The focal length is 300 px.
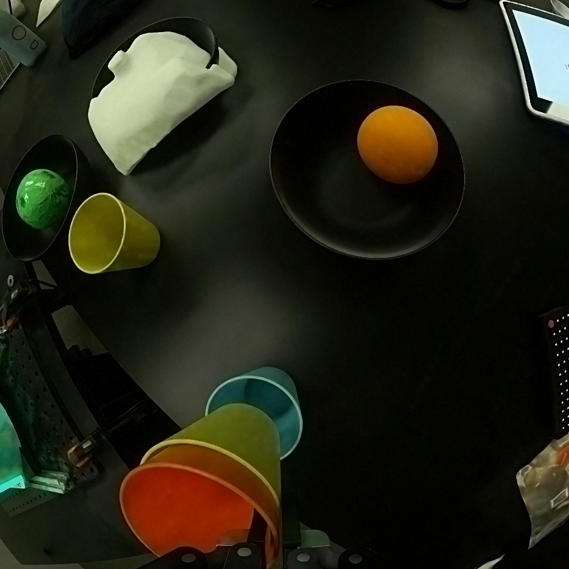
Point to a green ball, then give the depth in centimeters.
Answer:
(37, 198), 27.1 centimeters

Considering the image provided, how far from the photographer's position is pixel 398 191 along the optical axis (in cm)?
28.7

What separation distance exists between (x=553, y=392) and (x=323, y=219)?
339 mm

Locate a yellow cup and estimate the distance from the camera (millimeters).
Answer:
(102, 223), 286 millimeters

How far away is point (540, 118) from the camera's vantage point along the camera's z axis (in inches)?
10.39

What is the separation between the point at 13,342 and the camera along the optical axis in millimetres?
323

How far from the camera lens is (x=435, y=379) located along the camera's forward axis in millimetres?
281

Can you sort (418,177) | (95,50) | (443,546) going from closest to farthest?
(418,177) → (443,546) → (95,50)

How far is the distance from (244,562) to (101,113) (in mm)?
379

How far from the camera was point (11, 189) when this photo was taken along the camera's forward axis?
30.1 cm

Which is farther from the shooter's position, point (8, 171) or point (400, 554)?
point (8, 171)

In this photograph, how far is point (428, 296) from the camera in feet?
0.935

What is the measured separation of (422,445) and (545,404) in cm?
17.2

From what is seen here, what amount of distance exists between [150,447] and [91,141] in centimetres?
97.4

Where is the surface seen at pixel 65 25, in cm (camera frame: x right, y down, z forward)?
(-41.3, -50.2, 32.1)

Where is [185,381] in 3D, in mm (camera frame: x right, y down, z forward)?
(-110, 107, 316)

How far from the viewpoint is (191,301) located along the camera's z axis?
31.7 cm

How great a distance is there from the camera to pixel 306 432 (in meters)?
0.297

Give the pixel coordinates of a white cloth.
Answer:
[176, 76]

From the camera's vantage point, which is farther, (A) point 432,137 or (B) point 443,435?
(B) point 443,435
